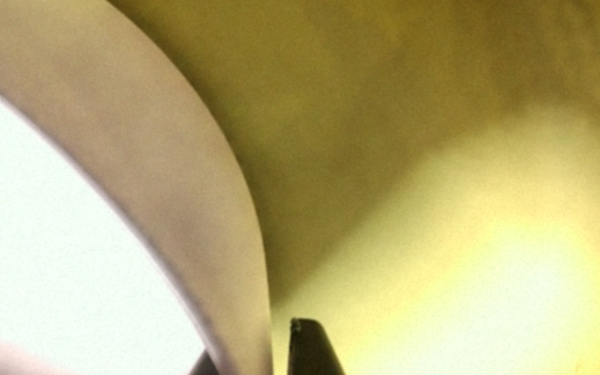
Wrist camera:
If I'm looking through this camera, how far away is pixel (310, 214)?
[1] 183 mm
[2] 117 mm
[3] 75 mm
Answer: 2
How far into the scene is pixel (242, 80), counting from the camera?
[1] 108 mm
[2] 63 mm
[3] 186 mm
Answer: 1
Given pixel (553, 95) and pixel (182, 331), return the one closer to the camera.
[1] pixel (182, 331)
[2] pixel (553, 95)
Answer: 2
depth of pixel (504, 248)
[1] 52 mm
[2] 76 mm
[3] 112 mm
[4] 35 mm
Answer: 3
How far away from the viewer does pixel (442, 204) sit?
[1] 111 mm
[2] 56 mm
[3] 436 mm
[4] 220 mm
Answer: 1
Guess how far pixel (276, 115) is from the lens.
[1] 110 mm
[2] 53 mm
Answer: 1
